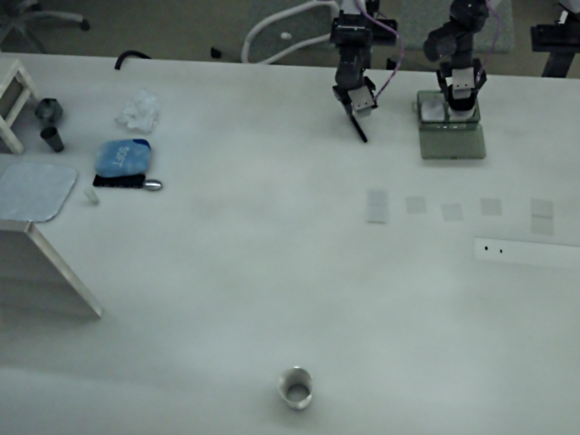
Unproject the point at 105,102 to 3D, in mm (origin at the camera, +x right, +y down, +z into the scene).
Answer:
(-573, -355, 1758)

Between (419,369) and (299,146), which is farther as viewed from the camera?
(299,146)

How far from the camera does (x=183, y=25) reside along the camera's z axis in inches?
123.46

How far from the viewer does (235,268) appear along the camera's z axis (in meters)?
1.394

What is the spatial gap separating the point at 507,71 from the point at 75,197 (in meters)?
2.123

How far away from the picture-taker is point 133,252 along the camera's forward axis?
1.444 meters

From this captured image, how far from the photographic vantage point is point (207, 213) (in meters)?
1.492

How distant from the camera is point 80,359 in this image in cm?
129.4

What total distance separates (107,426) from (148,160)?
0.708 m

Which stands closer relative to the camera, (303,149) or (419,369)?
(419,369)

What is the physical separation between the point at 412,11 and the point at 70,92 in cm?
136.6

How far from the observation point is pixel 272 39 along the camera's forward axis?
7.261 feet

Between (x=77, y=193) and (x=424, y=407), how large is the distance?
1055 millimetres

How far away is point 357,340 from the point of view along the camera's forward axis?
1.265 metres

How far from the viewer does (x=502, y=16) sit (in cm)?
223.8

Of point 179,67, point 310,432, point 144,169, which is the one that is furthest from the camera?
point 179,67

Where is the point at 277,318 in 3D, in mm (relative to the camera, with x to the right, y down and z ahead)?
(-28, 232, 1311)

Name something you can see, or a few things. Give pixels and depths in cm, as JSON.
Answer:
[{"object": "dark pen pot", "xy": [54, 140], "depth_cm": 160.8}, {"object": "blue packet", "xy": [119, 154], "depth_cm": 156.4}]
